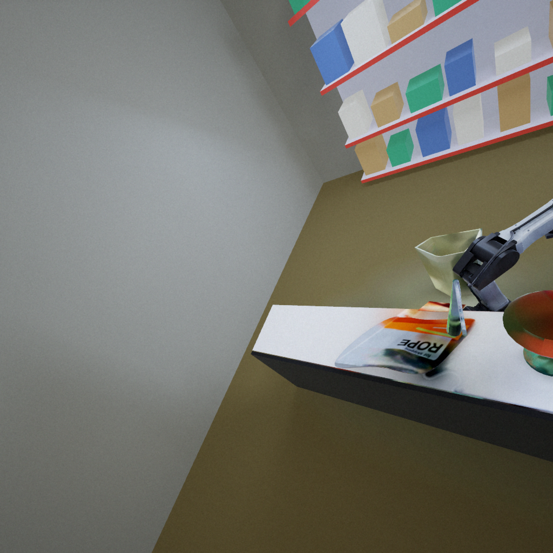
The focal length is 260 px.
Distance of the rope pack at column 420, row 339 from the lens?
Approx. 29.5 in.
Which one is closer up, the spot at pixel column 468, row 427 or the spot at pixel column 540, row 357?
The spot at pixel column 540, row 357.
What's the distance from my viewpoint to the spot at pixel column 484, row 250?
Approx. 27.2 in.
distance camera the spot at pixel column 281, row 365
Approx. 43.6 in.
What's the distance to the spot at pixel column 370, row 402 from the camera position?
Approx. 40.1 in.
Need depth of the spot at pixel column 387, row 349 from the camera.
Approx. 30.4 in.
